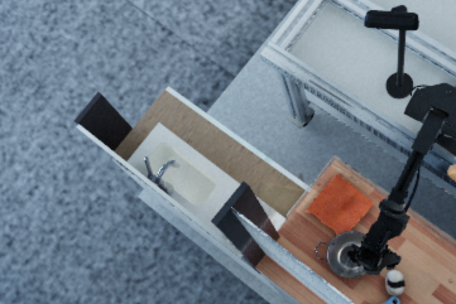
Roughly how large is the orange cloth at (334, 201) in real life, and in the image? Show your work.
True size ≈ 10.2 cm
Edge pixels: (321, 191), (358, 221)
Size in the image = √((358 − 321)² + (221 − 191)²) = 48 px
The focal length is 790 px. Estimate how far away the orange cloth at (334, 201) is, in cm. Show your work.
Distance from the camera = focal length × true size / size in the image = 790 × 10.2 / 48 = 167.9 cm
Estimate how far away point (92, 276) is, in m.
2.361
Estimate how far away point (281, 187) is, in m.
1.847
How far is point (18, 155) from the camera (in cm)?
249.1
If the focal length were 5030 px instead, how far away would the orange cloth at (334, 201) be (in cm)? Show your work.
Distance from the camera = focal length × true size / size in the image = 5030 × 10.2 / 48 = 1068.9 cm
